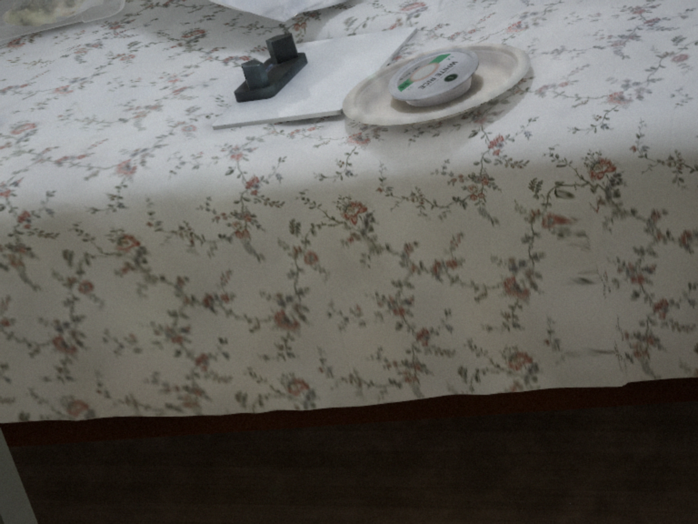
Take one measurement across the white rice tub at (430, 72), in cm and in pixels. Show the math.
True size: about 12.3 cm
Edge pixels: (390, 93), (478, 64)
Size in the image = sqrt((478 - 390)^2 + (93 - 64)^2) = 93 px
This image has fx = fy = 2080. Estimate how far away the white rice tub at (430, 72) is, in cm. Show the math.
Depth = focal length * true size / size in the image = 2080 * 12.3 / 93 = 275.1 cm
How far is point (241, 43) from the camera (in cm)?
311.6
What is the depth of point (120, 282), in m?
2.886
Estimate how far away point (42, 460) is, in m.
3.720
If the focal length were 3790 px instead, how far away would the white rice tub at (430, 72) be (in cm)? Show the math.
Depth = focal length * true size / size in the image = 3790 * 12.3 / 93 = 501.3 cm
